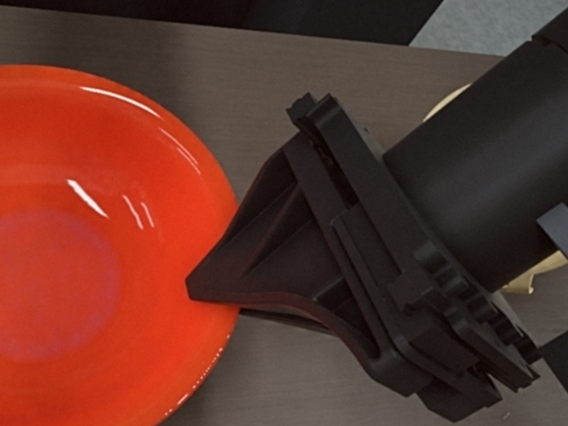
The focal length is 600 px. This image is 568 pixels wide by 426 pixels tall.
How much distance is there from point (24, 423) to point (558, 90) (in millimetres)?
212

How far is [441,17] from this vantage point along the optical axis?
1709 millimetres

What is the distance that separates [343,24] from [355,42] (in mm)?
199

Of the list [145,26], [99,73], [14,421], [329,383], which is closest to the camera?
[14,421]

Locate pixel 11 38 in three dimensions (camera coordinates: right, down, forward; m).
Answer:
(-0.167, -0.106, 0.357)

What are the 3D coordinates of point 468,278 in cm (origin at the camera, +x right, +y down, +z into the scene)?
(5.0, 1.8, 16.6)

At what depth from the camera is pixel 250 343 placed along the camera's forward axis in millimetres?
327

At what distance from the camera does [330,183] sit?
0.198 metres

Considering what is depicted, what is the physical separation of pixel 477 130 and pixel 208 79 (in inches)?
9.99

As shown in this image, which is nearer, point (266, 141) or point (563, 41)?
point (563, 41)

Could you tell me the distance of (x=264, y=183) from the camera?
231mm

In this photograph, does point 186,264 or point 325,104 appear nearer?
point 325,104

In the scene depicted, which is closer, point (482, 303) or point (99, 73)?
point (482, 303)

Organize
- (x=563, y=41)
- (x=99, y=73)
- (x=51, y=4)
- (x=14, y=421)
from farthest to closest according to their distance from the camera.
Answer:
1. (x=51, y=4)
2. (x=99, y=73)
3. (x=14, y=421)
4. (x=563, y=41)

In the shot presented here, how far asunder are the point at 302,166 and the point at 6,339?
5.89 inches

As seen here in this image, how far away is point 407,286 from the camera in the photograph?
15.3 centimetres

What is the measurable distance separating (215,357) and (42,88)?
14.6 centimetres

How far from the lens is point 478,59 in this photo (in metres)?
0.497

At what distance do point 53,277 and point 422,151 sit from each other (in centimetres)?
17.7

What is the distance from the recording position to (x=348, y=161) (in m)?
0.186

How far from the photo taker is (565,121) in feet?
0.536

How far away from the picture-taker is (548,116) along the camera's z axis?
0.165 metres

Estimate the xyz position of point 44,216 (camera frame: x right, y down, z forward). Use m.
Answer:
(-0.115, 0.002, 0.281)
